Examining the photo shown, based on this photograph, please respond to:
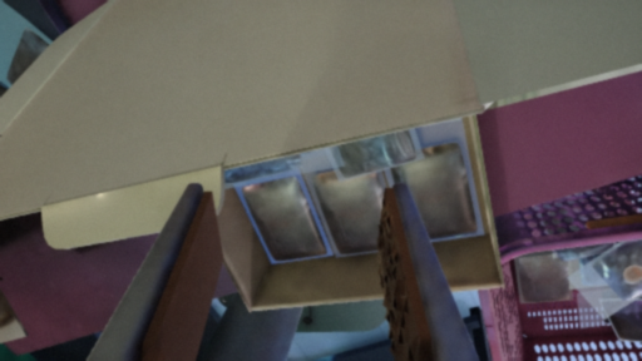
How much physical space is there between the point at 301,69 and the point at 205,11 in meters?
0.141

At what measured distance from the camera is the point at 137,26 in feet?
1.094

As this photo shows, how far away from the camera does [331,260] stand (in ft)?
1.896

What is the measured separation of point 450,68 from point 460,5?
0.143 feet

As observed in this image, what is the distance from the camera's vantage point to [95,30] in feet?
1.218

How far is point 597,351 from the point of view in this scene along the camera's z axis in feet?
3.010

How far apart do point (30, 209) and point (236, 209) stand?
0.355 meters

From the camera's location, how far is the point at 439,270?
8.5cm

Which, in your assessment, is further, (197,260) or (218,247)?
(218,247)

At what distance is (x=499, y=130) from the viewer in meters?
0.460

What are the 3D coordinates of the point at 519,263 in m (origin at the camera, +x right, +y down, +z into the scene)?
(0.409, 0.172, 0.876)

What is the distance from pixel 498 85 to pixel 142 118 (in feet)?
0.572

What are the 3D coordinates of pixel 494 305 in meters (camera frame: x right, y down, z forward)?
(0.267, 0.192, 0.654)

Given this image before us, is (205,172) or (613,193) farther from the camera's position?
(613,193)

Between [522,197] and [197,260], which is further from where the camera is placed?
[522,197]

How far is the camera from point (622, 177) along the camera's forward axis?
0.458 metres

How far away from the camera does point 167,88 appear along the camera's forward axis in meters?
0.238
